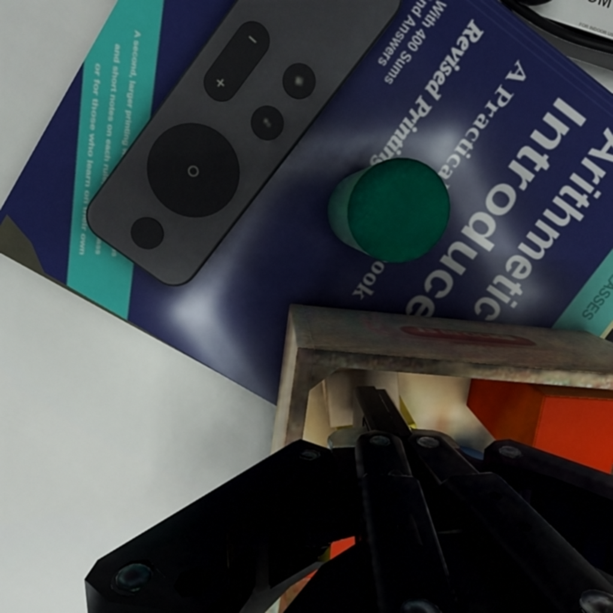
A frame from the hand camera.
- What distance is the coiled black cable @ [577, 41] from the camera at? Give it in centimeters.
- 20.9 centimetres.
- What distance is the dark grey remote @ [224, 103] from the camera at? Give it in centimeters.
- 17.9 centimetres.
- What distance is point [454, 515] from the camera at? Give it in centimeters.
- 9.8 centimetres.
